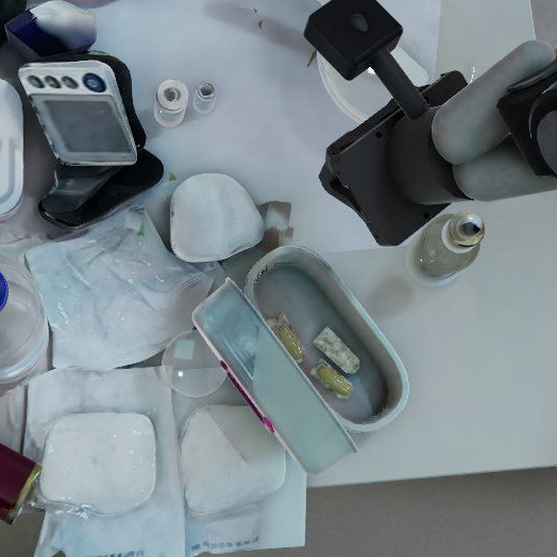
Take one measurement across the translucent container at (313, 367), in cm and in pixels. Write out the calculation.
Actual size: about 13.6 cm
Opposite edges: (246, 277), (363, 433)
Size in pixels = sqrt((363 - 246)^2 + (433 - 277)^2) = 195 px
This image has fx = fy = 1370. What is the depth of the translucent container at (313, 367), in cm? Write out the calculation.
Depth = focal length * actual size / size in pixels = 1370 * 13.6 / 195 = 95.5 cm
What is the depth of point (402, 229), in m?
0.81
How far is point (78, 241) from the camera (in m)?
1.00
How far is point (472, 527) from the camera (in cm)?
173.0
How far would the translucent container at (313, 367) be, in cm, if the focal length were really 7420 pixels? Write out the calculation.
Depth = focal length * actual size / size in pixels = 7420 * 13.6 / 195 = 517.5 cm
